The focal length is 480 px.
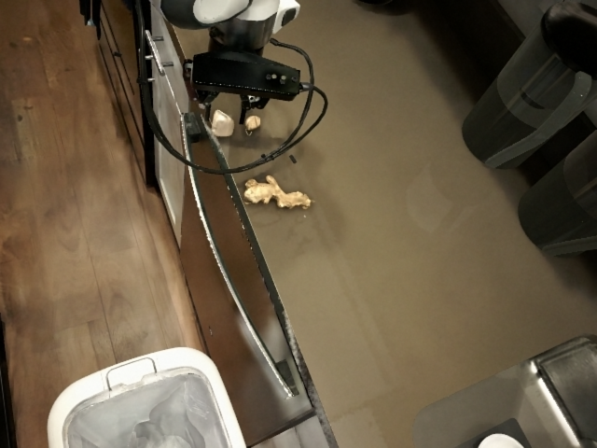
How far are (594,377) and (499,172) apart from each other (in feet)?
1.283

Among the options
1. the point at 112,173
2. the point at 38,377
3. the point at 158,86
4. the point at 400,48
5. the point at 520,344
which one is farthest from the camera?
the point at 112,173

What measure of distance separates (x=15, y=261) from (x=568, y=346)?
1.523 meters

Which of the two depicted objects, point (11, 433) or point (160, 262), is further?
point (160, 262)

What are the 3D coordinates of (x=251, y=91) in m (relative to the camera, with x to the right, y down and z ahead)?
(-0.059, -0.165, 0.601)

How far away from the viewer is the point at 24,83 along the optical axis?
1.837 metres

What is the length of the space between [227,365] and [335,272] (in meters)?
0.609

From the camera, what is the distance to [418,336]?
0.702 m

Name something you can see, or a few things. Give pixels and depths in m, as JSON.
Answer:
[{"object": "tan ginger root", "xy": [255, 197], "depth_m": 0.734}, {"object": "dark translucent pitcher", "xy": [518, 123], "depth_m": 0.801}]

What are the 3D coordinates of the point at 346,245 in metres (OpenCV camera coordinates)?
(0.075, 0.034, 0.747)

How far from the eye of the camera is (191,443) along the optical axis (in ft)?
3.281

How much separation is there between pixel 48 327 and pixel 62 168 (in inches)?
22.64

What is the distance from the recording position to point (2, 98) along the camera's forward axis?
178.3cm

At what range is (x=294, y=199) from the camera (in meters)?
0.747

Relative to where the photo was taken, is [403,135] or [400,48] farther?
[400,48]

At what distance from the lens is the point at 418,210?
0.814m

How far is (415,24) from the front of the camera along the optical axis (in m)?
1.061

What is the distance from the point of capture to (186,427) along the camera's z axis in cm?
100.6
